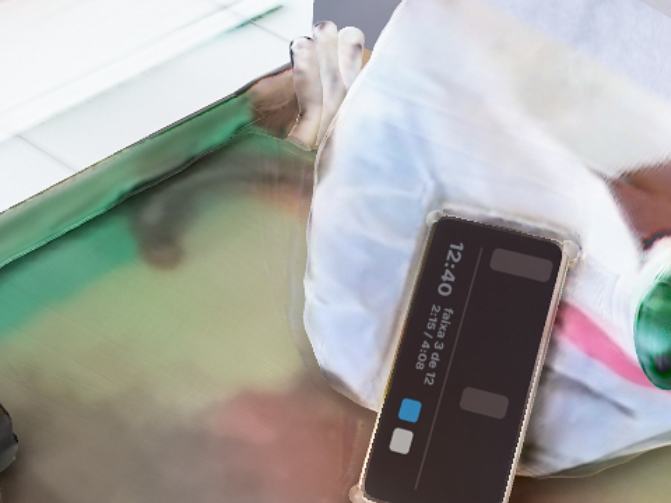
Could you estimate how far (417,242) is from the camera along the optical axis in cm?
103.2

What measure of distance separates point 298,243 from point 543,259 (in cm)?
21.1

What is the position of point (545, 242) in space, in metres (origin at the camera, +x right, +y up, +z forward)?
(0.113, 0.005, 1.015)

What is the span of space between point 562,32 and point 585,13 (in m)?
0.017

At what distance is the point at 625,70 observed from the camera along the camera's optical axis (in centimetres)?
96.0

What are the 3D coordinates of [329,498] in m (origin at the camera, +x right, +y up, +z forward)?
(-0.003, -0.130, 0.997)

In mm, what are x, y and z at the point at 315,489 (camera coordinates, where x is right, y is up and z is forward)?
(-11, -126, 1002)

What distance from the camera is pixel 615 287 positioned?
96.0 cm

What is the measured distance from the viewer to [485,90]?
3.302 feet

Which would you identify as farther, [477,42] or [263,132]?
[263,132]

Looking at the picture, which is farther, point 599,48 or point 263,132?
point 263,132

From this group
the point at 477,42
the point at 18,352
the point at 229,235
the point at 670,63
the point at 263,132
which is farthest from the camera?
the point at 263,132

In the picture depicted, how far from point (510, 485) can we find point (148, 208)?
1.095 feet

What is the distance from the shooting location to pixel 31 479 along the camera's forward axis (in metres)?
0.995

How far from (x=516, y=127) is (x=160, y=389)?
0.246 meters

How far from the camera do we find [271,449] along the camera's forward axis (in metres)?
1.025

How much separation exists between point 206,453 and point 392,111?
211mm

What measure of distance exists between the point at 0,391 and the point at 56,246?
13.6cm

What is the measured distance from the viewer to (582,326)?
1000mm

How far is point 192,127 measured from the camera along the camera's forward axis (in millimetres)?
1247

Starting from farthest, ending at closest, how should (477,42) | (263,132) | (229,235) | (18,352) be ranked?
(263,132) > (229,235) > (18,352) > (477,42)

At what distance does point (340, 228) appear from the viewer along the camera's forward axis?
3.454ft
